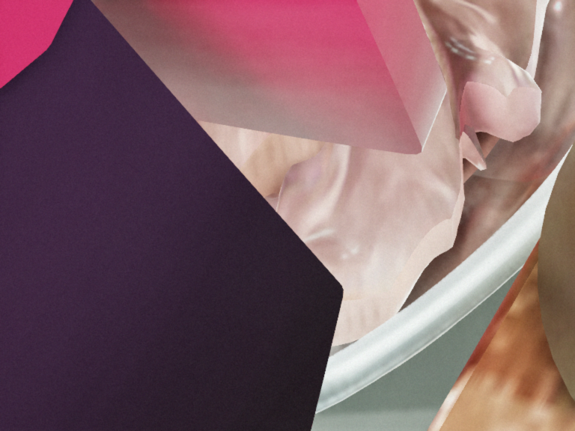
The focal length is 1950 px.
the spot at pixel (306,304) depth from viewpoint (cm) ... 60
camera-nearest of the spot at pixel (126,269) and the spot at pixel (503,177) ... spot at pixel (126,269)
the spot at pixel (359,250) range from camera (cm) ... 79
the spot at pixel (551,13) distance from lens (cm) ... 87
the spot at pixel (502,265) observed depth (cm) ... 67
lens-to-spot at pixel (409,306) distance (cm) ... 68
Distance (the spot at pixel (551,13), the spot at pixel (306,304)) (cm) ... 32
